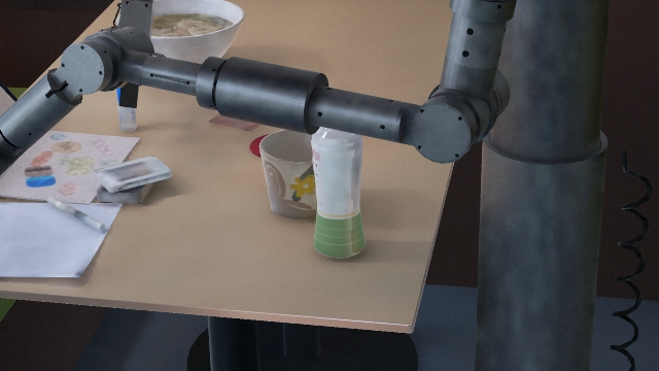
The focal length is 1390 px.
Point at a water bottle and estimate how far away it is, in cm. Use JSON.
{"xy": [333, 230], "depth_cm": 171.3}
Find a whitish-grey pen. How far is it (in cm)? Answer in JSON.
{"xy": [75, 214], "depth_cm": 183.1}
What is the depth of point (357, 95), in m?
1.287
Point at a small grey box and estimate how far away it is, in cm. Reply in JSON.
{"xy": [137, 194], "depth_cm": 186.6}
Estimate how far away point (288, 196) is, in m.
1.805
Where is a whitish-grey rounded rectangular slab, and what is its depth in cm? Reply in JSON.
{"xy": [137, 168], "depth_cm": 191.4}
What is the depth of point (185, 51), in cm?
219.2
